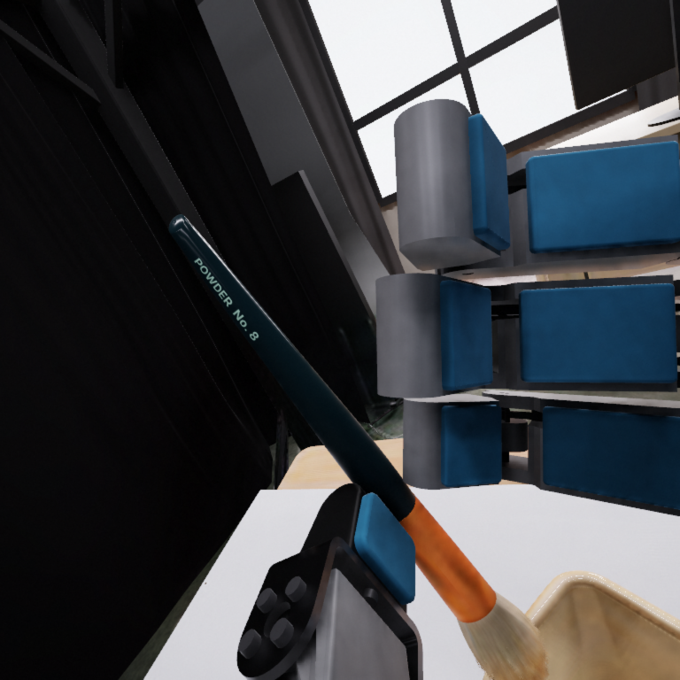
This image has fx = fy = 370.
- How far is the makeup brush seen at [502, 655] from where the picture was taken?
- 0.115 m
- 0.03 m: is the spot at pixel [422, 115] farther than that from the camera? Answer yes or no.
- Yes
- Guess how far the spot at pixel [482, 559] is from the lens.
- 0.304 m
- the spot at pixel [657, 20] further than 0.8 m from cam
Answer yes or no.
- Yes
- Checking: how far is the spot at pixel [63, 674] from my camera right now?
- 0.834 m
